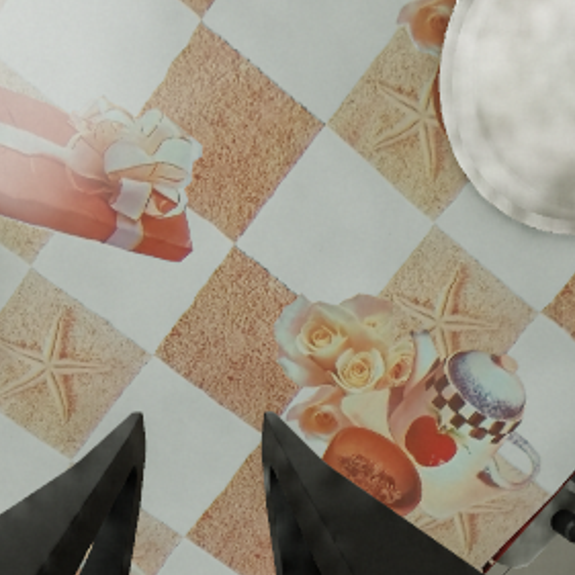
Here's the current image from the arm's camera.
1. Camera distance of the surface at (436, 310)? In cm, please. Roughly is fine.
About 20 centimetres.
2. Say the depth of the surface at (514, 357). In cm, please. Roughly is fine.
About 21 centimetres.
3. Next, the distance between the surface at (189, 193) and the surface at (154, 277). In cm, please. Roughly is fine.
About 4 centimetres.
4. What distance separates the surface at (203, 33) from the camera? In cm, please. Roughly is fine.
About 18 centimetres.
5. What is the distance between the camera and the surface at (557, 3)? In cm, please. Roughly is fine.
About 17 centimetres.
6. What's the distance to the surface at (189, 193) from the camera position? In cm, please. Roughly is fine.
About 18 centimetres.
